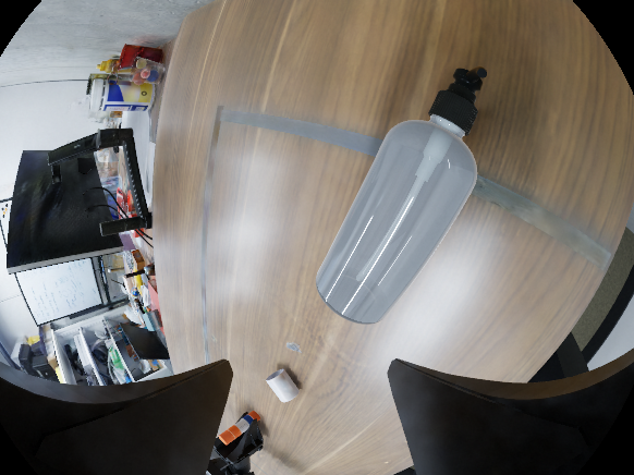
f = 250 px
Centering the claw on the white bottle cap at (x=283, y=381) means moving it 3.6 cm left and 23.1 cm down.
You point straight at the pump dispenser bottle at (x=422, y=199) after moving 6.3 cm right and 5.9 cm up.
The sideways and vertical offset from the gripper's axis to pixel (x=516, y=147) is 15.9 cm right and 10.1 cm up.
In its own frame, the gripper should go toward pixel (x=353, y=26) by 4.4 cm right and 20.7 cm up.
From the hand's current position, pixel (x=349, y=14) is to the right.
